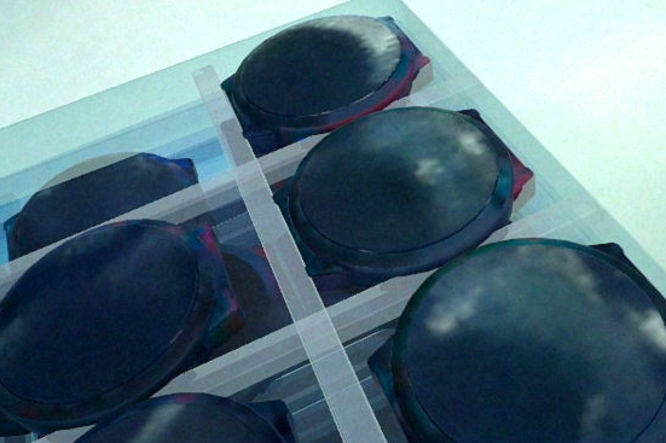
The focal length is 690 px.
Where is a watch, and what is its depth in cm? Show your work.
Position in the image: (294, 104)
Endpoints: (234, 112), (408, 37)
Size in pixels = √((408 - 234)² + (112 - 37)²) = 189 px
True size ≈ 5.5 cm
Depth = focal length · true size / size in pixels = 690 · 5.5 / 189 = 20.1 cm
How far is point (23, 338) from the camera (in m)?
0.149
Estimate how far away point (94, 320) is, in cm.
14.9
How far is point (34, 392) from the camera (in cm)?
13.9
